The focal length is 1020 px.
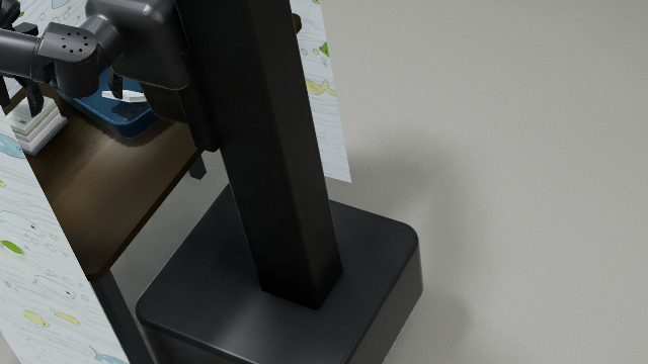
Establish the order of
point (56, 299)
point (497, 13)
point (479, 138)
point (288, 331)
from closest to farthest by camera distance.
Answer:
point (56, 299), point (288, 331), point (479, 138), point (497, 13)

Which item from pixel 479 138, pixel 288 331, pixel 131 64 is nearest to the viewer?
pixel 131 64

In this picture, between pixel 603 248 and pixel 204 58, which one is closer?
pixel 204 58

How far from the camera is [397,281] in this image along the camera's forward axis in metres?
2.67

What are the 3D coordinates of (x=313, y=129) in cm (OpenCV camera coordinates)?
(-2.4, -11.8, 230.5)

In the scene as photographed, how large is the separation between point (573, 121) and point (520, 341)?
0.90 metres

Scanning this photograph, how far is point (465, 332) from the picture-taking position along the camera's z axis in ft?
9.50

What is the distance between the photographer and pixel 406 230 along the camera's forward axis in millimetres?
2760

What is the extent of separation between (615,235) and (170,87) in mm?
1559

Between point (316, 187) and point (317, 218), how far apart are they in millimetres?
93

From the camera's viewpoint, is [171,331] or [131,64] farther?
[171,331]

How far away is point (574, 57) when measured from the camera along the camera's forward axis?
11.910 feet

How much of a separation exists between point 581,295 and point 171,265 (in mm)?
1173

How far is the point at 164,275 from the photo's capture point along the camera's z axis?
2.77 m

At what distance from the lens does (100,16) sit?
6.760 feet

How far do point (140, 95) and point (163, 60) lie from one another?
19.77 inches

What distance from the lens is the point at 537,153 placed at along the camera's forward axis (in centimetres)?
333.5

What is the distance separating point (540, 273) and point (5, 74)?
1.60 meters

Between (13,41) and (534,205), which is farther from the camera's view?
(534,205)

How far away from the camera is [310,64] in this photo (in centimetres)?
294.3

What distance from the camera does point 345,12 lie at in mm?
3995

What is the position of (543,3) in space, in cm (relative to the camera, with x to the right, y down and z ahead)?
(83.4, -68.0, 386.2)

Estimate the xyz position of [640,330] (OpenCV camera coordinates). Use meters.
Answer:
(0.879, 0.412, 2.820)
